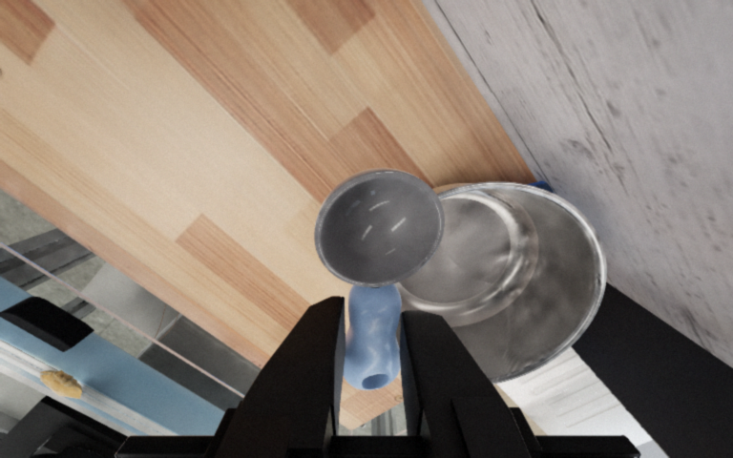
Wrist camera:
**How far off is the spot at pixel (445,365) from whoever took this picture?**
0.063 meters

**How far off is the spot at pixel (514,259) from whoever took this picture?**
0.169 meters

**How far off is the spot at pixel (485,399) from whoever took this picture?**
0.052 meters

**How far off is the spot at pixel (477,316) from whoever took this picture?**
0.178 meters

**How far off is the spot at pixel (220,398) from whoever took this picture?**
0.499 meters

